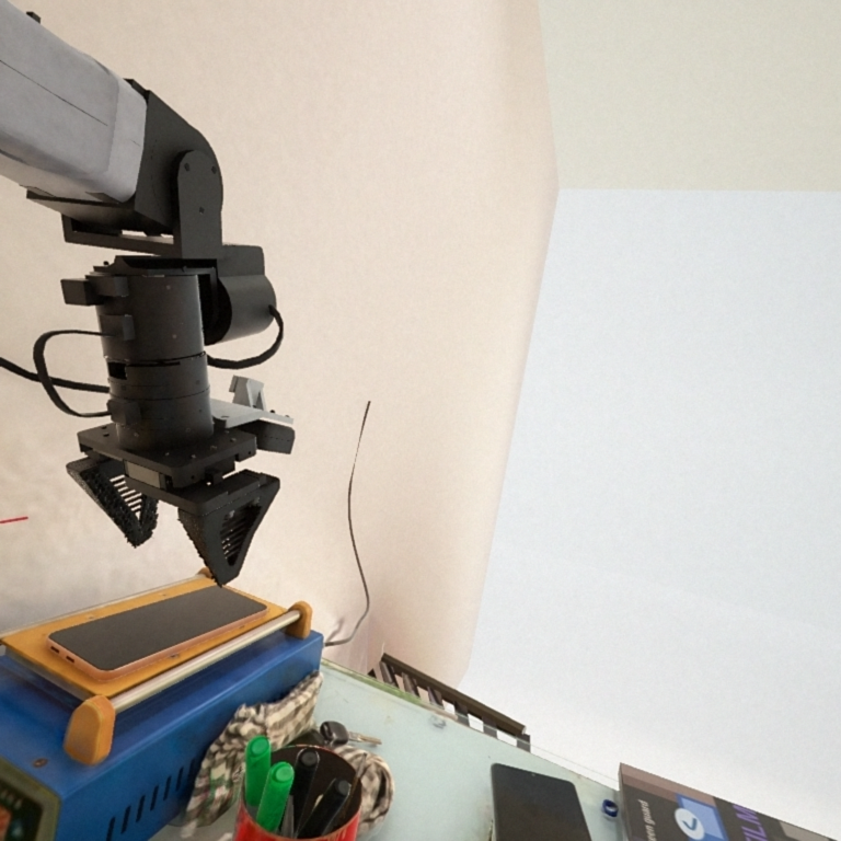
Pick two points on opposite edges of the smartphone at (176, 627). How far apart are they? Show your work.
Actual size ≈ 15.9 cm
Endpoints: (66, 660), (262, 603)
Apparent size = √((262 - 66)² + (660 - 603)²) = 204 px
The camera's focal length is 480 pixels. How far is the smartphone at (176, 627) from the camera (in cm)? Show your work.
Depth = focal length × actual size / apparent size = 480 × 15.9 / 204 = 37.4 cm
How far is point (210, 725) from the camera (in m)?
0.36
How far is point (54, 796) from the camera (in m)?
0.26
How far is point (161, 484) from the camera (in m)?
0.29
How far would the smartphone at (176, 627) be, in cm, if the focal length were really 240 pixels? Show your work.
Depth = focal length × actual size / apparent size = 240 × 15.9 / 204 = 18.7 cm
